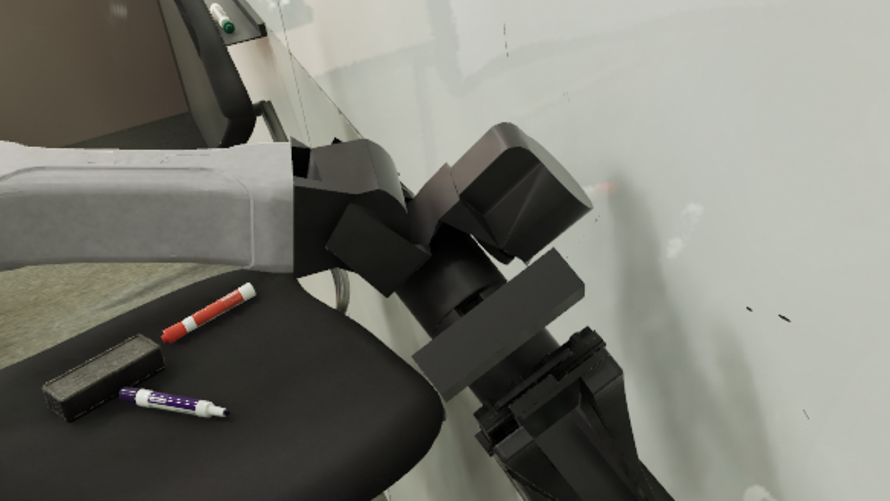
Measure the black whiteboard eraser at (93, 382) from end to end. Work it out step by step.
True span ≈ 13.2 cm
Edges: (49, 407), (159, 348)
Span in pixels = √((159 - 49)² + (407 - 348)²) = 125 px
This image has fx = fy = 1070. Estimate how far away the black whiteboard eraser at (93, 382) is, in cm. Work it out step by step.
Distance = focal length × true span / span in pixels = 1070 × 13.2 / 125 = 113.0 cm
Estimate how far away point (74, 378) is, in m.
1.15
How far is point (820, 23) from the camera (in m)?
0.41
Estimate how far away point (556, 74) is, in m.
0.66
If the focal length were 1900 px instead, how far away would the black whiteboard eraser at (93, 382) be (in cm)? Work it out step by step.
Distance = focal length × true span / span in pixels = 1900 × 13.2 / 125 = 200.6 cm
